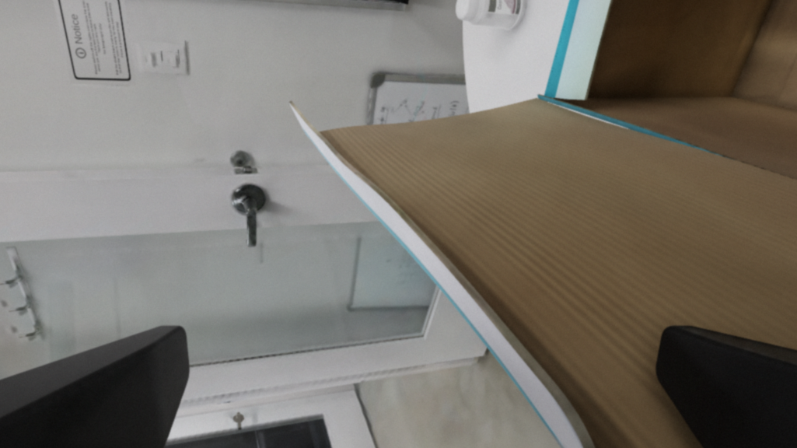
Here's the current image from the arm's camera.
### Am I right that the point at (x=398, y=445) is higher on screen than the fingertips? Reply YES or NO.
NO

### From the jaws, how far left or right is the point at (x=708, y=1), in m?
Right: 0.209 metres

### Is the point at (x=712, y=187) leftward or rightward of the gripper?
Right

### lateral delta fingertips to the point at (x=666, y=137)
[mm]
Right: 128 millimetres

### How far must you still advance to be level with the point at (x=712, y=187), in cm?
About 8.7 centimetres

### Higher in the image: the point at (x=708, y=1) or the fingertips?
The point at (x=708, y=1)

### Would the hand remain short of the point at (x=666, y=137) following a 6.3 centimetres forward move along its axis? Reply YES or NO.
YES

